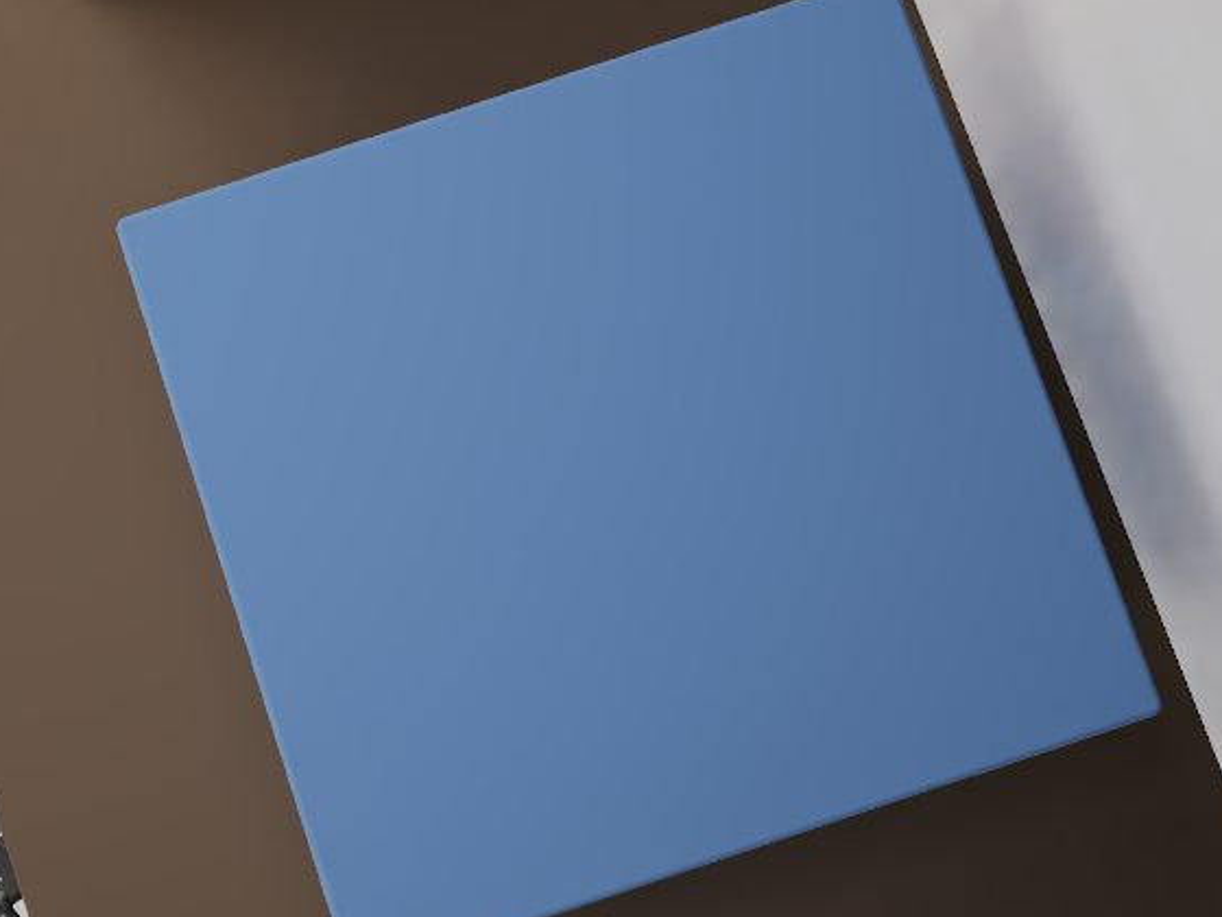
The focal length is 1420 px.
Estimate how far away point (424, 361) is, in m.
0.31
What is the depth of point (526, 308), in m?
0.31
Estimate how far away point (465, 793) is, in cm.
29.8
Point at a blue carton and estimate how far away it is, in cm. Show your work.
Position in the image: (485, 487)
Endpoints: (233, 601), (1025, 338)
Apparent size = sqrt((1025 - 233)^2 + (601 - 338)^2) = 835 px
Physical size ≈ 17.8 cm
Depth = focal length * physical size / apparent size = 1420 * 17.8 / 835 = 30.3 cm
